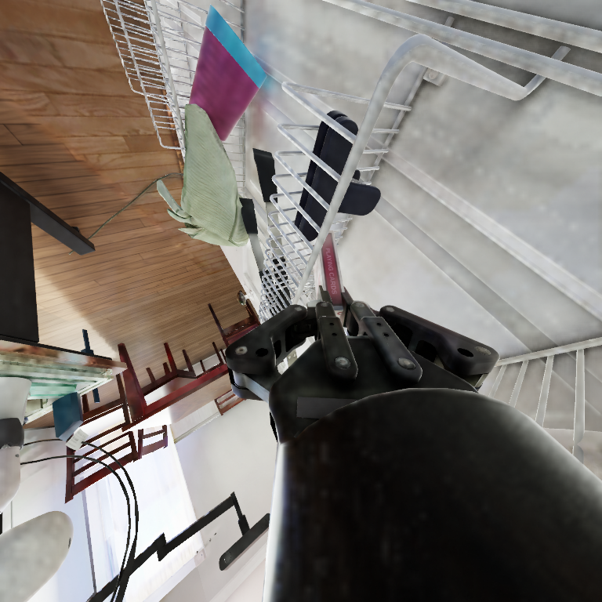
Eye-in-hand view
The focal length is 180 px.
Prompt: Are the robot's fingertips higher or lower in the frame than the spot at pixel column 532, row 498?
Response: higher

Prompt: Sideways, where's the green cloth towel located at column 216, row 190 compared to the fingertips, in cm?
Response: left by 16.0 cm

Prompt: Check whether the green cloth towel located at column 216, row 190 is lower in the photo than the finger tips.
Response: no

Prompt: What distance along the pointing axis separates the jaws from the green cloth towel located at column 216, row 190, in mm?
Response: about 189 mm

